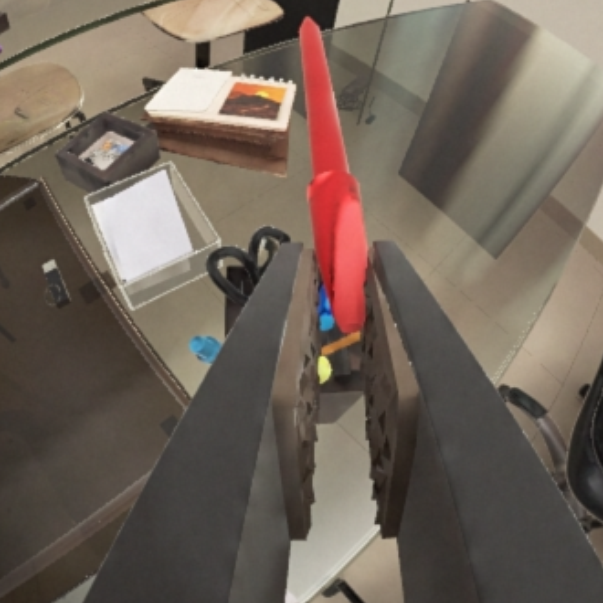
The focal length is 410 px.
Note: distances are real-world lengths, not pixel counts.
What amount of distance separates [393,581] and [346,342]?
0.961m

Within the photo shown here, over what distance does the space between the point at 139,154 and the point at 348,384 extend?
0.306 meters

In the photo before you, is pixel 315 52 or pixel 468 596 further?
pixel 315 52

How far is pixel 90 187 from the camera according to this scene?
36.3 cm

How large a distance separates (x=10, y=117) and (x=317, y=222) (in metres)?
1.141

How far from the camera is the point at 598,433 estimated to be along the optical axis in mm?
563

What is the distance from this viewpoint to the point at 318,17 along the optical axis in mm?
1187

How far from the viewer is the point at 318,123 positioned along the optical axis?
3.56 inches

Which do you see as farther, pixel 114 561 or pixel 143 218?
pixel 143 218

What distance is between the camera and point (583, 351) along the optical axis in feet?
4.008

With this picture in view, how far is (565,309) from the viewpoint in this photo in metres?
1.297

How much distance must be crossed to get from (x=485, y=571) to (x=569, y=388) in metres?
1.461

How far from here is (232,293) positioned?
22.3 cm

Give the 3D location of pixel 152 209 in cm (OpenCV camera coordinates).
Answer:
(-11.8, -7.0, 30.2)

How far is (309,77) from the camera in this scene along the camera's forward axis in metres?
0.105

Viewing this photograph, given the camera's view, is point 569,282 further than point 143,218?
Yes

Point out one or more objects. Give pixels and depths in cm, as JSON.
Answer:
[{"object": "dark paper clip box", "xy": [128, 165], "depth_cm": 36.2}, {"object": "desk calendar", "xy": [189, 116], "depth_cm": 37.7}, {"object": "red pen", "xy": [315, 72], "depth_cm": 10.5}, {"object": "black scissors", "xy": [247, 258], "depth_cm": 23.0}, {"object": "large rectangular tray", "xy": [97, 386], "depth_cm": 29.0}]

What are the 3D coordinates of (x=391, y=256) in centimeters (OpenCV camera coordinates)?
(1.5, -0.7, 6.7)
